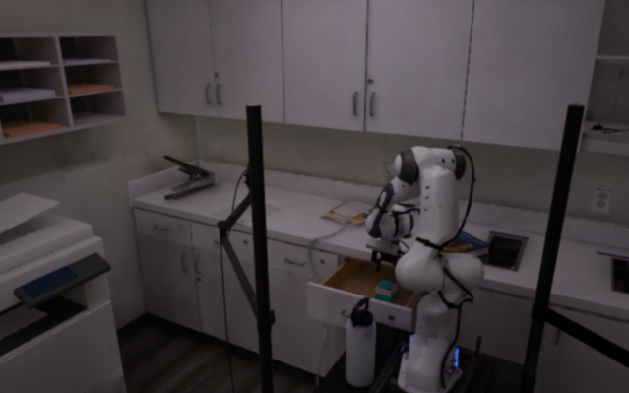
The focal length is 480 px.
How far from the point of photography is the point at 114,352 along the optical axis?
6.612 feet

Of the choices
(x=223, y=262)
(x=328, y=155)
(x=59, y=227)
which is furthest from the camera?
(x=328, y=155)

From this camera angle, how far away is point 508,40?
6.017ft

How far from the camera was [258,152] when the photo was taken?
36.83 inches

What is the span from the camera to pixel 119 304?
2852 millimetres

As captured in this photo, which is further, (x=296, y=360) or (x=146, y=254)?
(x=146, y=254)

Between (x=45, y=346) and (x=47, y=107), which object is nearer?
(x=45, y=346)

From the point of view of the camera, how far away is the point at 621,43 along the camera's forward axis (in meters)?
1.92

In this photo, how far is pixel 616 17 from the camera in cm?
190.7

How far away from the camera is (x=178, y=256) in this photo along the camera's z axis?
8.951ft

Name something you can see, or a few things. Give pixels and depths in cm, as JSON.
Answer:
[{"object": "cabinet door", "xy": [411, 95], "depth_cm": 208.3}, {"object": "white bottle", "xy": [355, 352], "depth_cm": 143.1}, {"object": "large heavy duty stapler", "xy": [189, 190], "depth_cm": 287.8}]

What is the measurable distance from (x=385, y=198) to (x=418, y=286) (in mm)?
397

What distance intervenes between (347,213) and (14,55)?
1.70m

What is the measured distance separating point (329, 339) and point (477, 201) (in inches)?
40.03

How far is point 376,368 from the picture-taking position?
5.099 feet

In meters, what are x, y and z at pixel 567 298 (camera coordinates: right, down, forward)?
(0.924, 0.374, 1.741)

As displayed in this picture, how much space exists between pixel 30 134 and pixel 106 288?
69.5cm

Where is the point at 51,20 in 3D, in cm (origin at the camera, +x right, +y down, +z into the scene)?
(-123.5, -82.8, 223.8)
